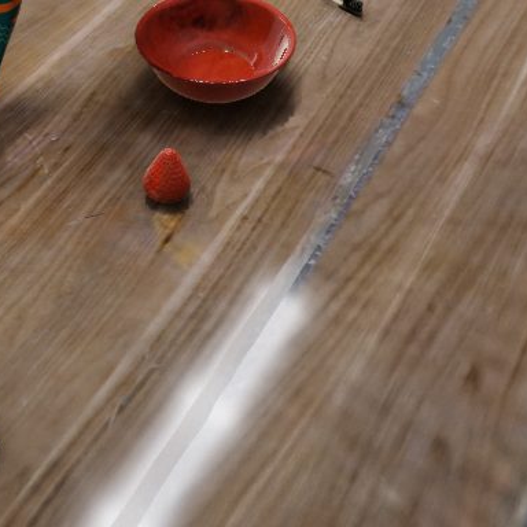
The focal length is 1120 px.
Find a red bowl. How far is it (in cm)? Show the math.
Pixel: (227, 47)
Opposite edges: (139, 52), (293, 52)
Span in pixels = 293 - 139 = 154 px
Physical span ≈ 15.4 cm
Distance = focal length * physical span / span in pixels = 1120 * 15.4 / 154 = 112.0 cm
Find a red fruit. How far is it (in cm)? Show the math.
Pixel: (170, 181)
Opposite edges: (151, 163), (185, 196)
Span in pixels = sqrt((185 - 151)^2 + (196 - 163)^2) = 47 px
Physical span ≈ 4.4 cm
Distance = focal length * physical span / span in pixels = 1120 * 4.4 / 47 = 104.9 cm
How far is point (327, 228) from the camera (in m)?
1.03
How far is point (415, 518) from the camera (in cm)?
82.1
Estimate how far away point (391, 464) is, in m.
0.85
